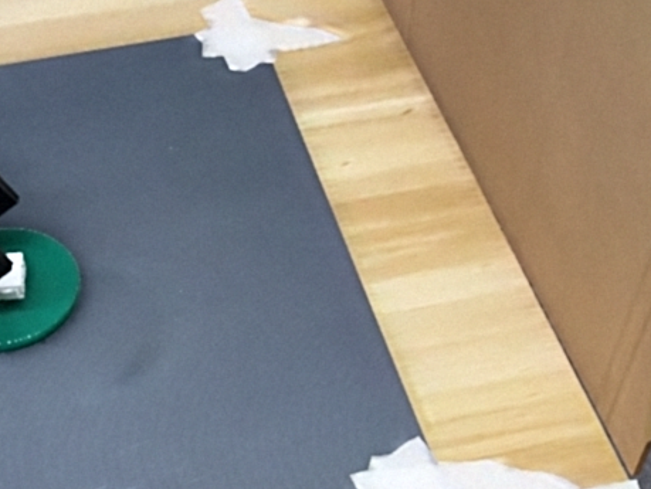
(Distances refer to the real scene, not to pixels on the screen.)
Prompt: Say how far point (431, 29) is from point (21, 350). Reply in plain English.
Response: Roughly 0.328 metres.

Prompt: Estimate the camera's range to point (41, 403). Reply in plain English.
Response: It's 0.642 metres away.

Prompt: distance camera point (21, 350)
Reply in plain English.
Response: 0.665 metres.

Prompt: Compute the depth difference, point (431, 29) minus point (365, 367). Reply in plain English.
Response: My estimate is 0.134 metres.

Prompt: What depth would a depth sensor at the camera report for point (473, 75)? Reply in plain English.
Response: About 0.748 metres.

